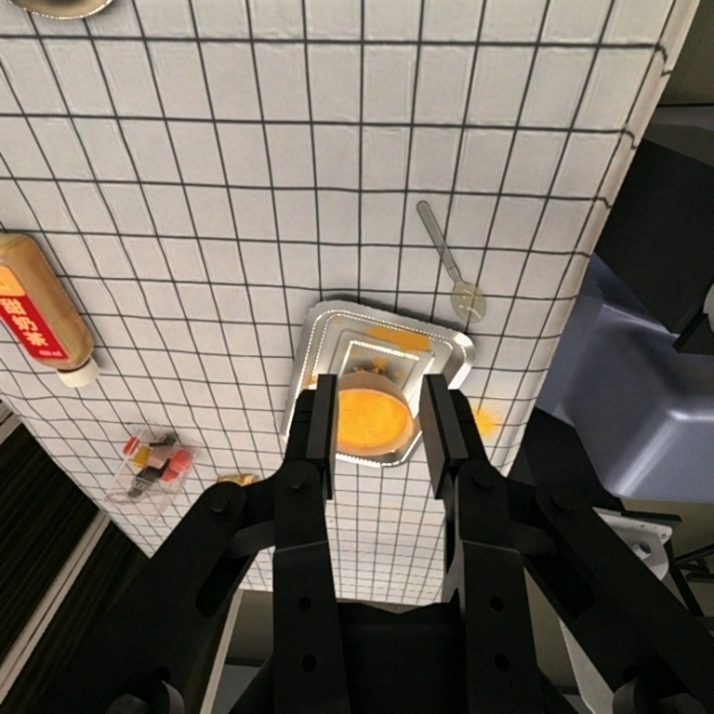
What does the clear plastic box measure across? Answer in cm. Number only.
8.3
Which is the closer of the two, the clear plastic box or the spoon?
spoon
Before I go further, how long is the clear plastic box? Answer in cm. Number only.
13.2
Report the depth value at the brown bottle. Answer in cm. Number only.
35.9
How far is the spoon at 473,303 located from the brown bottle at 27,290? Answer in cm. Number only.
43.2
